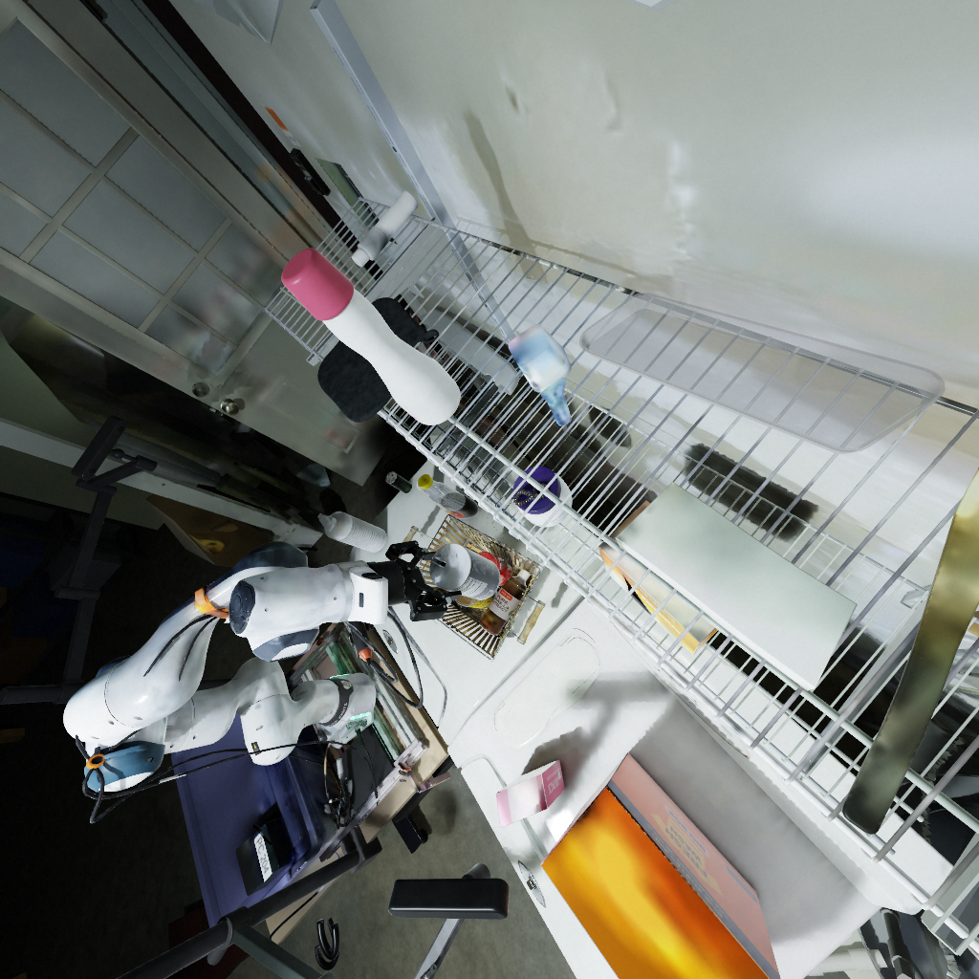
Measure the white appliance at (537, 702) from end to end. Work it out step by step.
True span ~ 31.6 cm
Opposite edges: (501, 739), (593, 647)
Span in the image = sqrt((593 - 501)**2 + (739 - 647)**2) = 130 px
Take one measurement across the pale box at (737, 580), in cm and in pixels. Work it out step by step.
True span ~ 6.6 cm
Opposite edges: (711, 618), (764, 544)
Span in the image = sqrt((764 - 711)**2 + (618 - 544)**2) = 91 px
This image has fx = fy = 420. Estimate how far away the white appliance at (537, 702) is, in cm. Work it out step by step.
Distance from the camera = focal length * true span / span in the image = 420 * 31.6 / 130 = 102.1 cm
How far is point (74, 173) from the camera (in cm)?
122.2
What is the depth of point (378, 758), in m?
1.22
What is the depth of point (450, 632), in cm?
116.0
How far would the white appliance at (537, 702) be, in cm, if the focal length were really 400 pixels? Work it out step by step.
Distance from the camera = focal length * true span / span in the image = 400 * 31.6 / 130 = 97.2 cm
